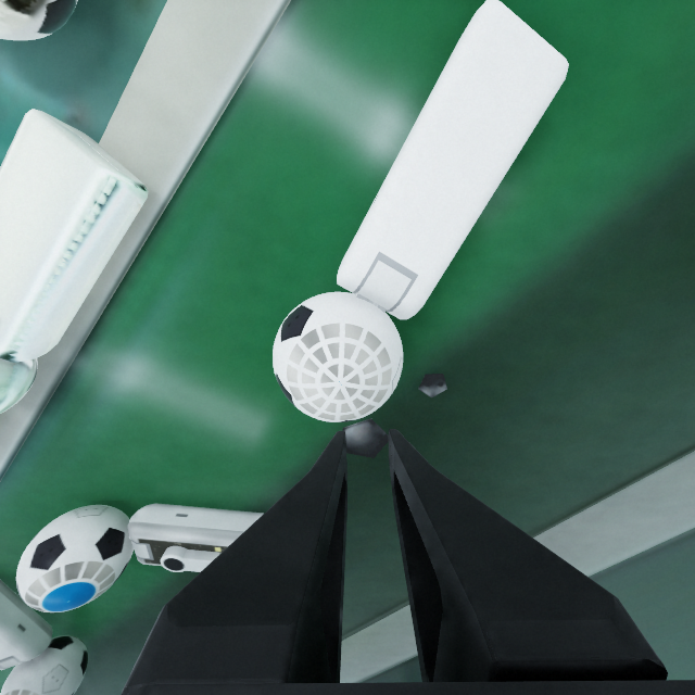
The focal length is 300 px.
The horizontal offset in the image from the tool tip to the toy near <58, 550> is 0.196 m to the left.
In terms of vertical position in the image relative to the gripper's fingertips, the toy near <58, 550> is further down.
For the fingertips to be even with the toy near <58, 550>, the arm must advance 0.032 m.
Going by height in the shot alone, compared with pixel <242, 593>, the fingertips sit higher.
